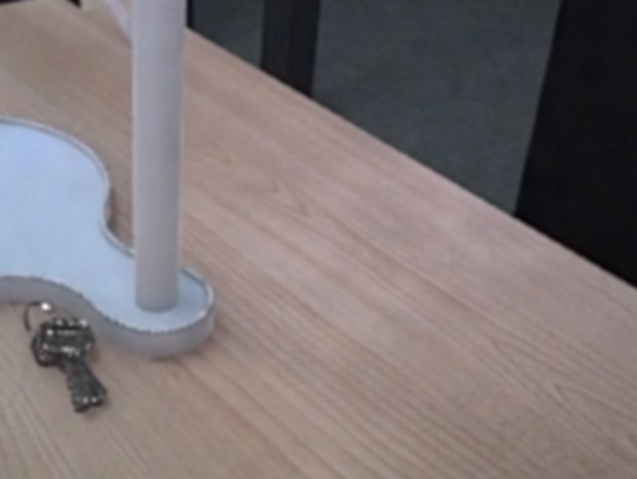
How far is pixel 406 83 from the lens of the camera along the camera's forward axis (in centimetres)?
222.2

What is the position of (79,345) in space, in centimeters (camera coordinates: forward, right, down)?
(45.2, -10.5, 4.6)

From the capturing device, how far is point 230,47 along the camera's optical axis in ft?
7.541

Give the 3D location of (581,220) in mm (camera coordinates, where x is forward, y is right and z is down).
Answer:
(745, 192, -14)

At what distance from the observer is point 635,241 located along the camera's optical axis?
71.5 cm

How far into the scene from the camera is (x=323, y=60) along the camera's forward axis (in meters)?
2.287

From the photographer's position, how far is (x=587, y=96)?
27.79 inches

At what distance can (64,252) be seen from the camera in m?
0.504

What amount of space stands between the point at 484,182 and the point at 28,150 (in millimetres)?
1383

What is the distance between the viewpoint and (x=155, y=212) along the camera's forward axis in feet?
1.445

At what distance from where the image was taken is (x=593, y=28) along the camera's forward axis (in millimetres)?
684

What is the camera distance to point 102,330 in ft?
1.538

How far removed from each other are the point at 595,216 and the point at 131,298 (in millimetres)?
387

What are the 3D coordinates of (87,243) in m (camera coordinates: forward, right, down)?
(0.512, -0.115, 0.002)

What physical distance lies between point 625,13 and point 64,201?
1.244 feet
